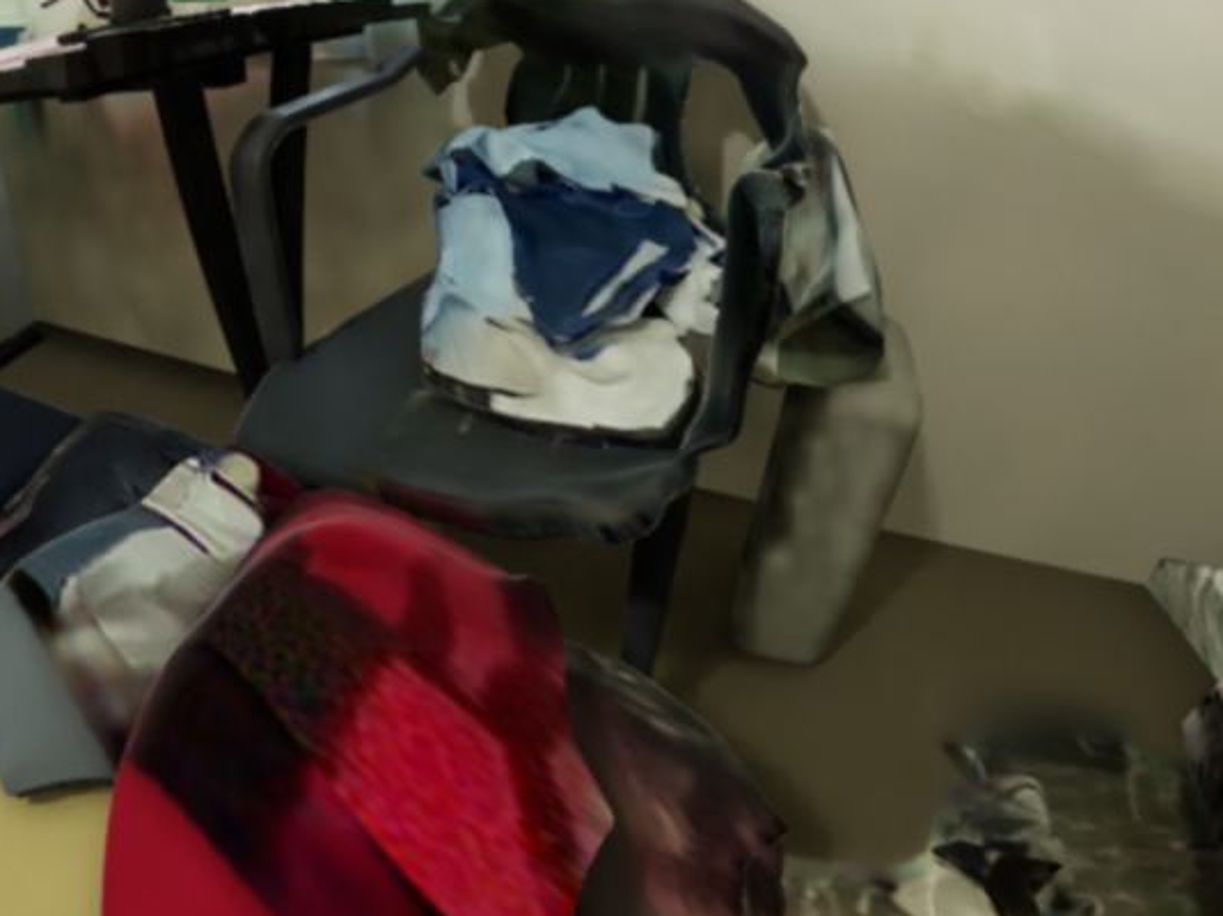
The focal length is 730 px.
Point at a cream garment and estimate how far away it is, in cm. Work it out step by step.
Pixel: (543, 374)
Endpoints: (421, 343), (691, 388)
Apparent size = sqrt((691 - 421)^2 + (388 - 343)^2) = 274 px
Real size ≈ 25.8 cm
Distance from the camera = focal length * real size / apparent size = 730 * 25.8 / 274 = 68.7 cm
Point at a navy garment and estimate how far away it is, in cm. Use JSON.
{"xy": [571, 230], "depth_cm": 74.1}
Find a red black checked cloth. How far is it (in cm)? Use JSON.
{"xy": [427, 862], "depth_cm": 26.1}
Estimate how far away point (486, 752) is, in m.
0.317
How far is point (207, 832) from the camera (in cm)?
24.3
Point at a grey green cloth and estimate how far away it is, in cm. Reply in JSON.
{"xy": [830, 291], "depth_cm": 60.7}
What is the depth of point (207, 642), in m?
0.320
